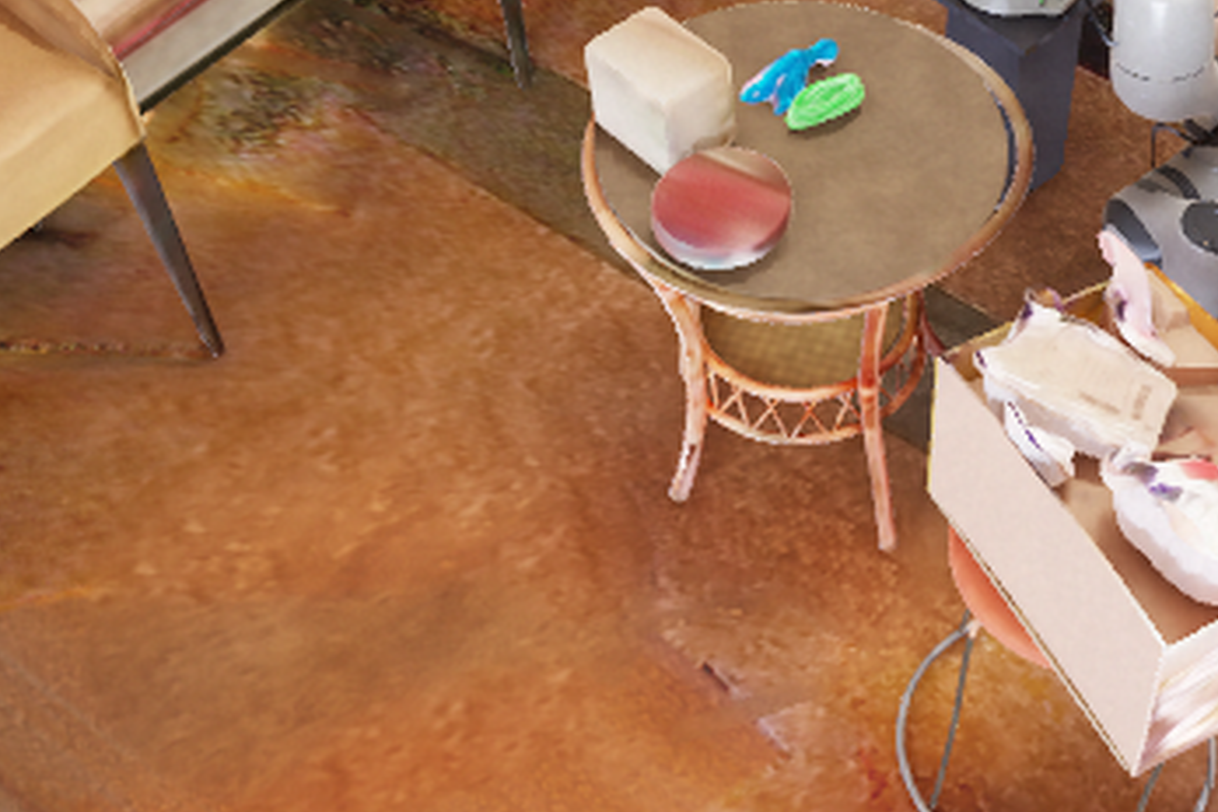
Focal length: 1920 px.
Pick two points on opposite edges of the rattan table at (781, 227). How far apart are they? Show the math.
True size ≈ 65.5 cm
Opposite edges: (682, 500), (863, 7)
Size in the image = sqrt((863 - 682)^2 + (500 - 7)^2) = 525 px
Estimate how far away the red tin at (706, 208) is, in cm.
197.5
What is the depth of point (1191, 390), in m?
1.819
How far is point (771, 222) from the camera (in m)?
1.975
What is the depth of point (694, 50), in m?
2.004
